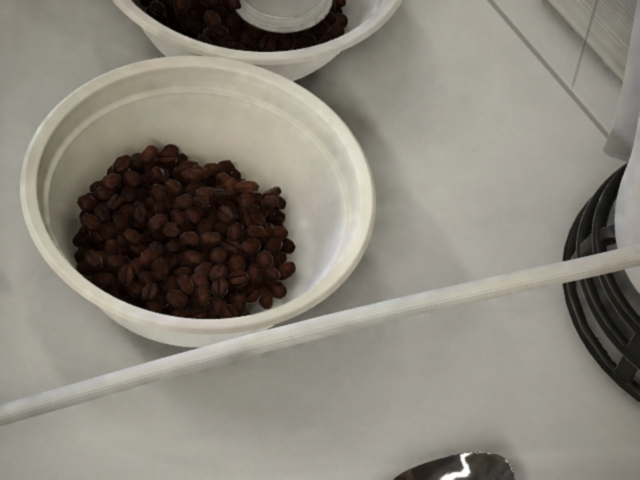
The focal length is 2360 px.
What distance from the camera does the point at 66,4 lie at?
1.17 meters

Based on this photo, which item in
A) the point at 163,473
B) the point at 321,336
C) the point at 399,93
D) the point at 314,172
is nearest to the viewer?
the point at 321,336

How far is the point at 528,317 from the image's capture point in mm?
1082

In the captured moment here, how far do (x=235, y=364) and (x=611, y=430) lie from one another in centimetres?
16.9

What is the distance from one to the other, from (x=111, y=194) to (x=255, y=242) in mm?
69

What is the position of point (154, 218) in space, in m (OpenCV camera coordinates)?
(-0.074, -0.010, 1.056)

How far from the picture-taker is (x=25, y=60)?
114.6 centimetres

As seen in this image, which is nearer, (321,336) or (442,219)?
(321,336)

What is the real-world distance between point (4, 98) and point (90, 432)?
0.635 feet

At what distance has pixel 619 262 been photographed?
3.063 feet

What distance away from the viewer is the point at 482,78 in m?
1.17

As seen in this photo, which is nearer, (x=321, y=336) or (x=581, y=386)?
(x=321, y=336)

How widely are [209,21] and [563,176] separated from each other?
0.19 meters

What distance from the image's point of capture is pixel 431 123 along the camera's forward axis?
1148mm

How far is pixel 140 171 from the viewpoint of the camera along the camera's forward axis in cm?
108.6

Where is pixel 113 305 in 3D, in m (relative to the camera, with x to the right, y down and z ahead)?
(-0.087, 0.028, 0.995)

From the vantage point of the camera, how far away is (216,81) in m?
1.09
